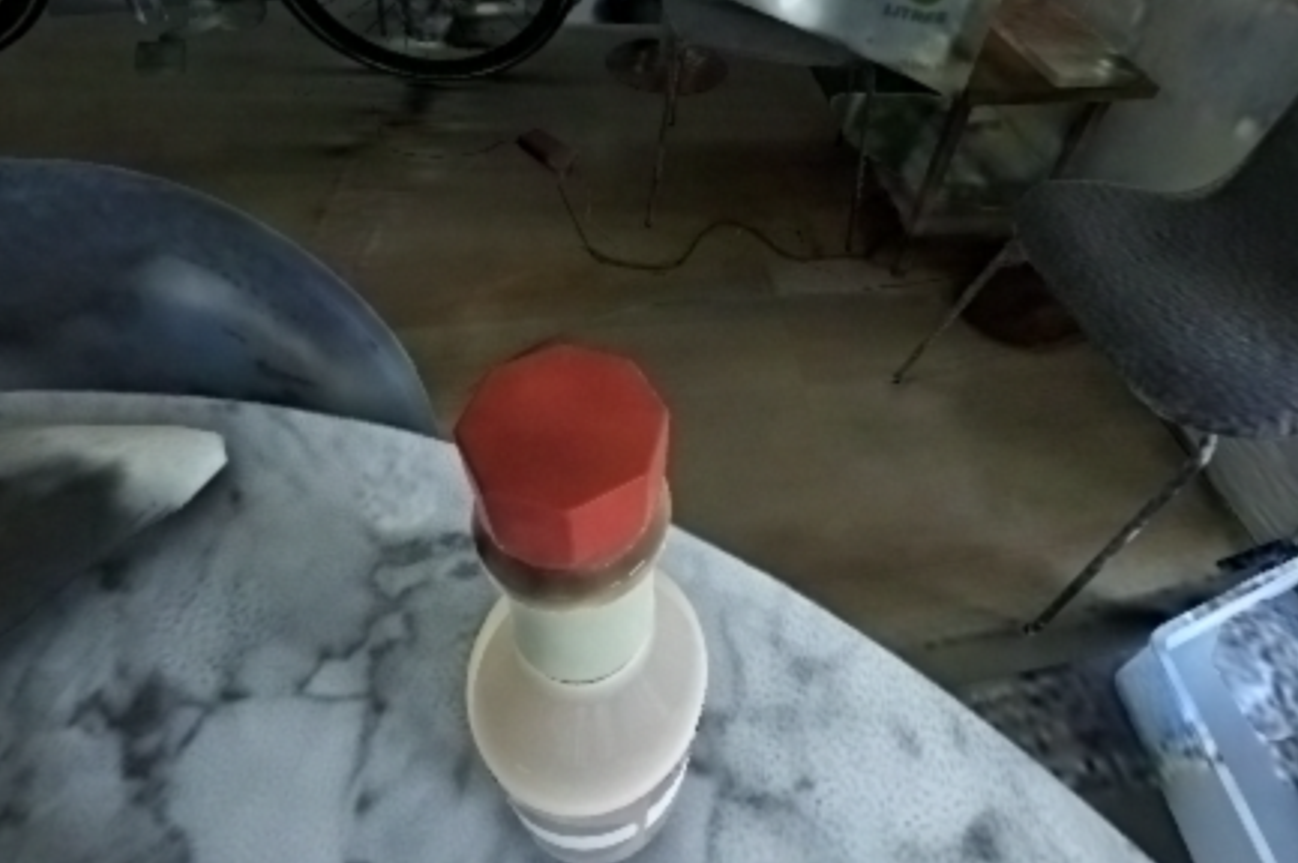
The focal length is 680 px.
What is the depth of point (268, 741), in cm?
20.0
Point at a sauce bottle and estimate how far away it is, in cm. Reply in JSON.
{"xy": [559, 741], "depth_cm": 11.7}
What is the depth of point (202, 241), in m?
0.282
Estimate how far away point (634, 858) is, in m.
0.190
